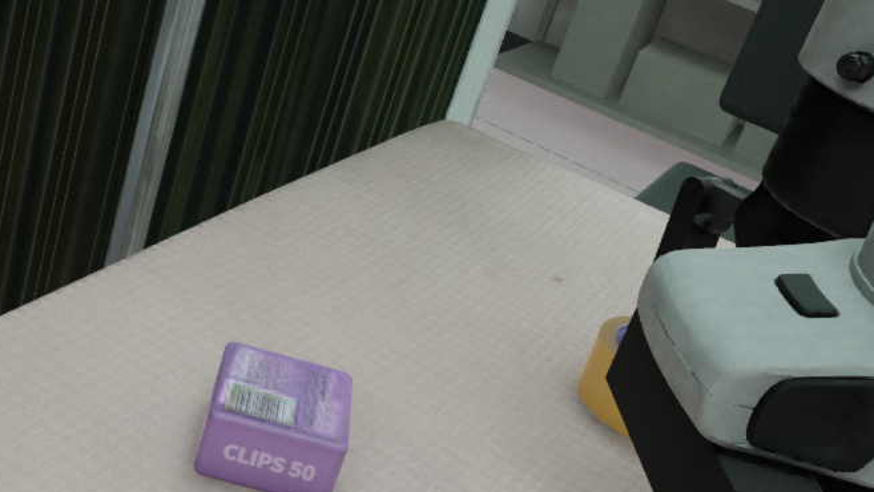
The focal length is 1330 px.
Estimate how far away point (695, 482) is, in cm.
31.0
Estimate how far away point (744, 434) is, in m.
0.300
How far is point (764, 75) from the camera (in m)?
2.185
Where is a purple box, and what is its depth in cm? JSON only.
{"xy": [286, 418], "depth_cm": 62.5}
